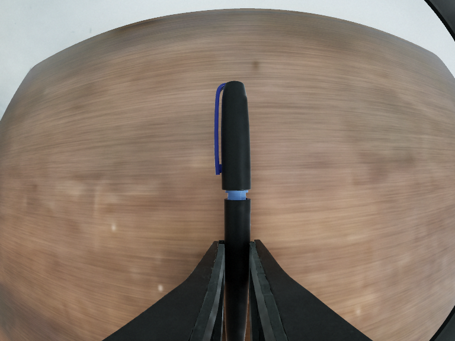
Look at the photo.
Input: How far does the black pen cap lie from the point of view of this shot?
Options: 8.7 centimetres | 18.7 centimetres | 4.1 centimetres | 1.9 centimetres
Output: 8.7 centimetres
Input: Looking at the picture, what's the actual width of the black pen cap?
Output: 1.7 centimetres
